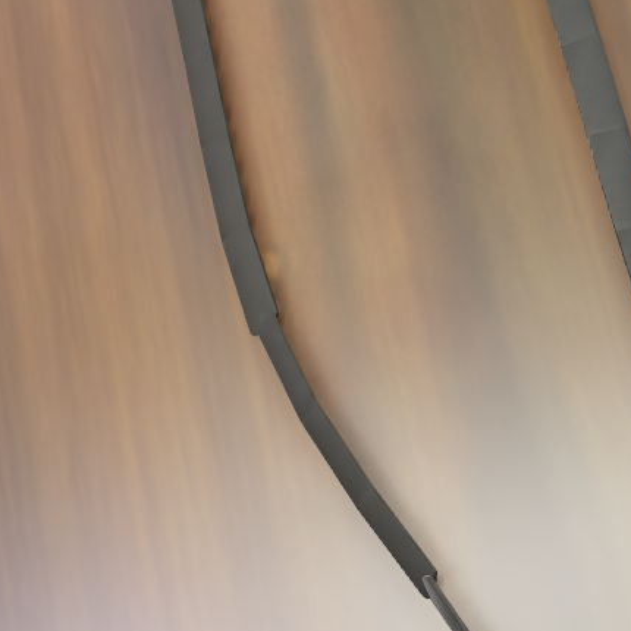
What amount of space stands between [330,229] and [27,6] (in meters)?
0.111

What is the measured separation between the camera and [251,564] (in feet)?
1.166

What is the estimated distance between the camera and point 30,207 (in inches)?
15.88

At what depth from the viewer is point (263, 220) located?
15.13 inches

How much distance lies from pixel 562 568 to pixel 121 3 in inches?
7.64

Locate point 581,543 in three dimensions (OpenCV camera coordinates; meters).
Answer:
(0.060, 0.052, 0.336)

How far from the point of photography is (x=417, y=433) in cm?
35.5

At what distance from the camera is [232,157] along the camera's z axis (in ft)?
1.267

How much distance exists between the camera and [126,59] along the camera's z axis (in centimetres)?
41.0

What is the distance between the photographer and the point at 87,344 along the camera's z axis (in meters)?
0.386

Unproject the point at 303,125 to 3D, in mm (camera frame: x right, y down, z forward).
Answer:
(-3, -48, 390)

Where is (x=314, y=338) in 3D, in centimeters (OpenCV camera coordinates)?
(0.0, 0.6, 37.0)

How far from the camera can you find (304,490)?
35.8 centimetres

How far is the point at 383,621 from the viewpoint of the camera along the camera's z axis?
0.342 metres

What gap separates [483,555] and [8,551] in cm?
11.8

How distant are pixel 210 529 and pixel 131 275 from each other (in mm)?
70
